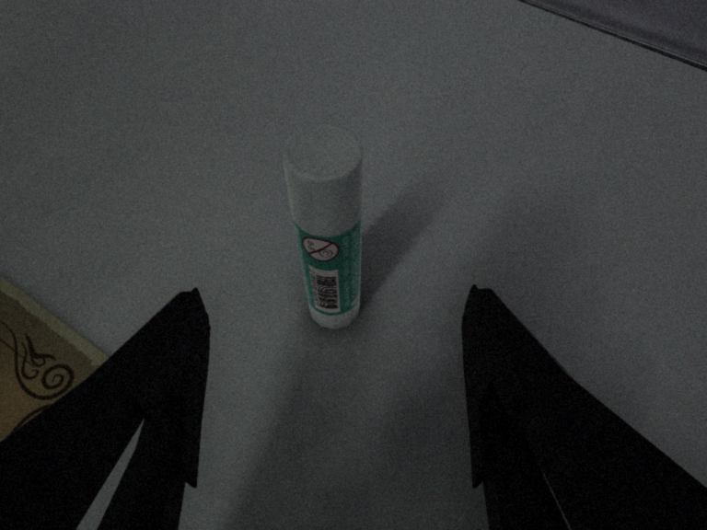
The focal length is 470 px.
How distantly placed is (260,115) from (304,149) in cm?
13.9

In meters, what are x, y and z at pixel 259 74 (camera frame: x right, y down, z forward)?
(-0.051, -0.103, 0.252)

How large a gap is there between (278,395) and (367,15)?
0.23 meters

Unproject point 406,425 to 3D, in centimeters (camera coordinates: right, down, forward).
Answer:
(1.8, 5.3, 15.5)

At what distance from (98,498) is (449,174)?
182mm

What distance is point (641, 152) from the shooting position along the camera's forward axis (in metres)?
0.22

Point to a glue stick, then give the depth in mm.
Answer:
[328,201], 110 mm

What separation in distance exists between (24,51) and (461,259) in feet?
0.88

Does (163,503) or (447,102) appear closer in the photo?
(163,503)

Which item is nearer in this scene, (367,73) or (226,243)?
(226,243)

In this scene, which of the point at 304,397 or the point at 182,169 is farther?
the point at 182,169

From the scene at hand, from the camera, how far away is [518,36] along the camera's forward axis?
0.27 meters

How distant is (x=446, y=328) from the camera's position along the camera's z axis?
0.17 m

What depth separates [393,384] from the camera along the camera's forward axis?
6.40 inches

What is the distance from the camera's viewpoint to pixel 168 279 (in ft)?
0.61

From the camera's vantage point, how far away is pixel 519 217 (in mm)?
201

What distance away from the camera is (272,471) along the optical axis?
0.15 metres

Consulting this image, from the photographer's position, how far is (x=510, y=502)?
0.09 m
